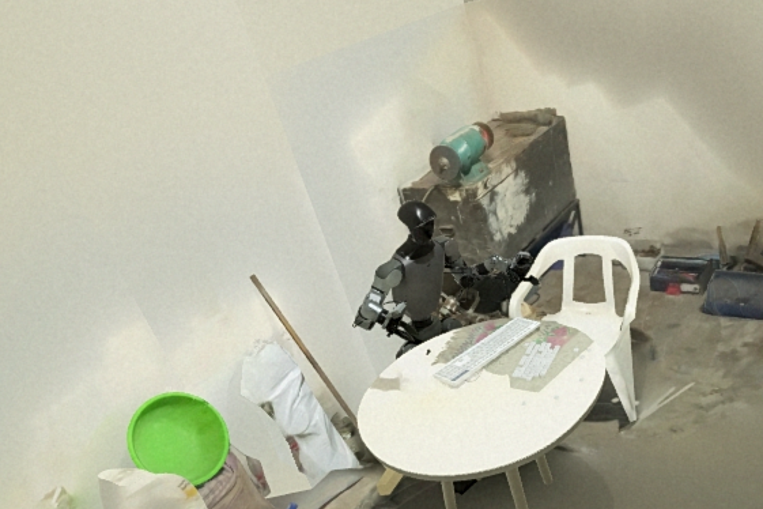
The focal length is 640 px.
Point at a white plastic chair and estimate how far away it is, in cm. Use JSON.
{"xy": [605, 321], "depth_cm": 301.4}
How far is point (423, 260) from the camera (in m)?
2.373
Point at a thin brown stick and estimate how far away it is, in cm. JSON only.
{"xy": [275, 309], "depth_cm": 271.2}
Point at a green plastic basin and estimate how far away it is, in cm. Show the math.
Position in the image: (172, 437)
Edge pixels: (129, 421), (228, 450)
Size in pixels = sqrt((228 - 129)^2 + (450 - 421)^2) = 103 px
Actual size ≈ 39.3 cm
Distance = focal length * actual size / size in pixels = 640 * 39.3 / 103 = 244.2 cm
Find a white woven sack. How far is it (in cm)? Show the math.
Position in the image: (323, 447)
Edge pixels: (246, 355), (332, 469)
Size in pixels = sqrt((332 - 246)^2 + (469 - 355)^2) = 143 px
Actual size ≈ 63.5 cm
Distance = focal length * actual size / size in pixels = 640 * 63.5 / 143 = 284.2 cm
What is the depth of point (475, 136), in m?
3.391
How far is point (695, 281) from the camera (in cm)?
366.4
